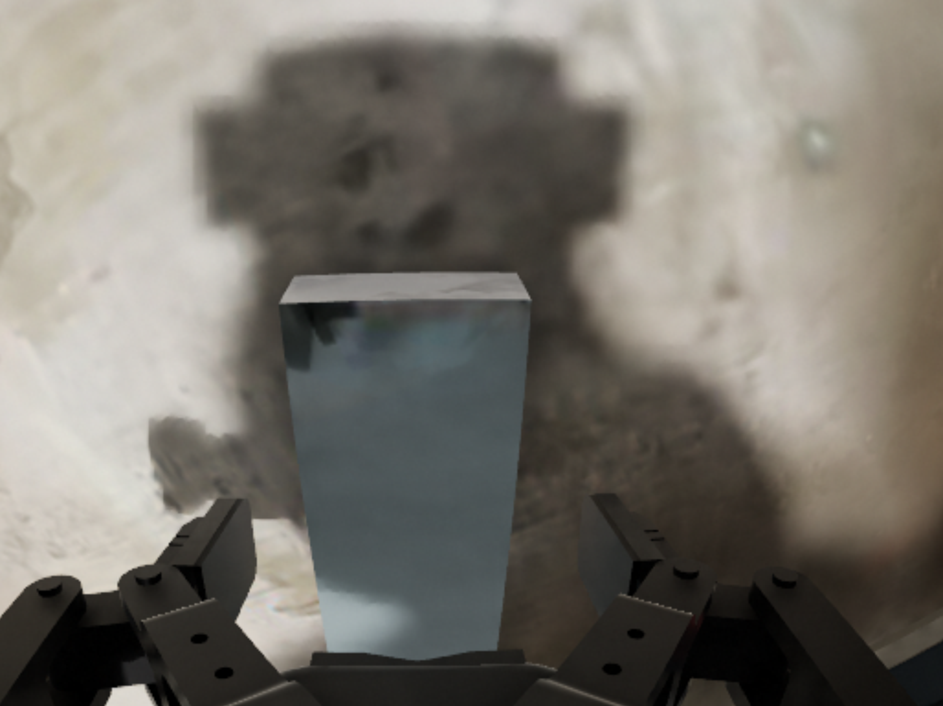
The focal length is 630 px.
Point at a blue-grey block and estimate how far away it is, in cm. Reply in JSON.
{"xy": [386, 475], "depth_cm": 14.4}
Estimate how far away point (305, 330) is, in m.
0.125
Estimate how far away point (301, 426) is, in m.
0.137
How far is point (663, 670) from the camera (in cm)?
7.1
